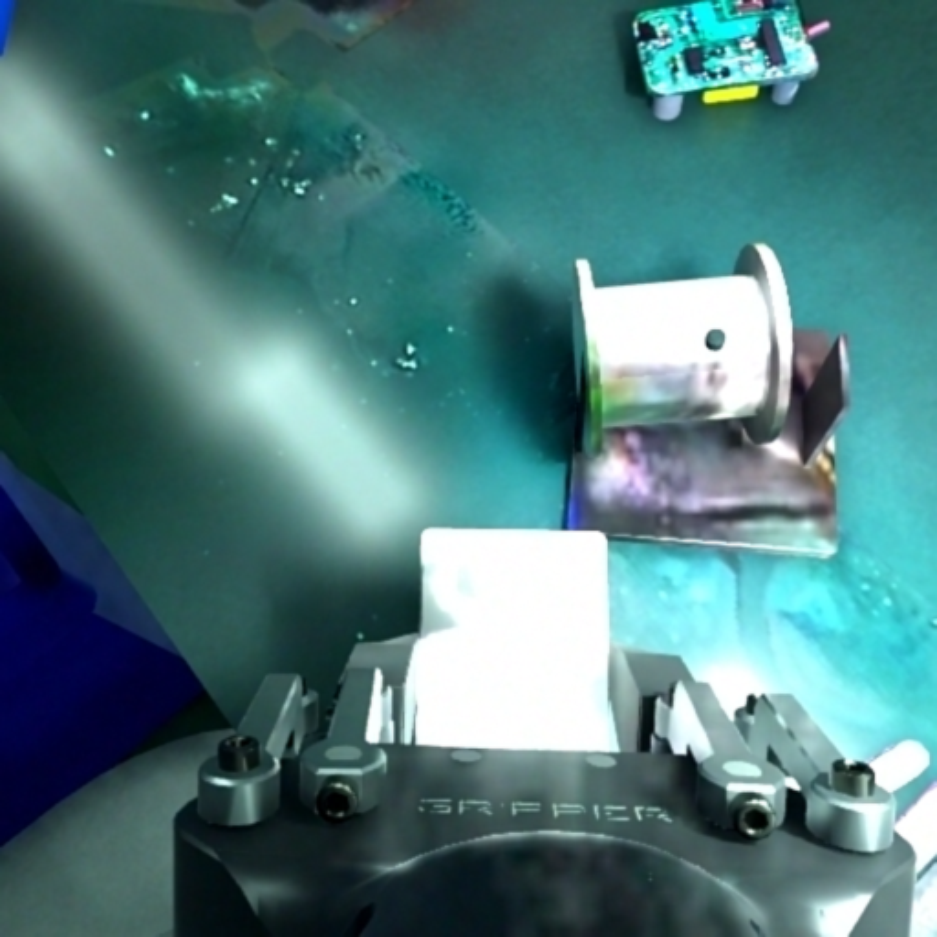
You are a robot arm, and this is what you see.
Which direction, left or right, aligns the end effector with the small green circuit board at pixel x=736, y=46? Right
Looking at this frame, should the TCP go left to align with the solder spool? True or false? False
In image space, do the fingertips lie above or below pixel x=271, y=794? Above
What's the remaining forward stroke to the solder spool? 0.039 m
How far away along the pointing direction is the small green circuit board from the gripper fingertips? 0.135 m
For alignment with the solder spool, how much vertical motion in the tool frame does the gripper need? 0.061 m up
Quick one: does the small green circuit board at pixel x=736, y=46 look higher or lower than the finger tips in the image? Higher
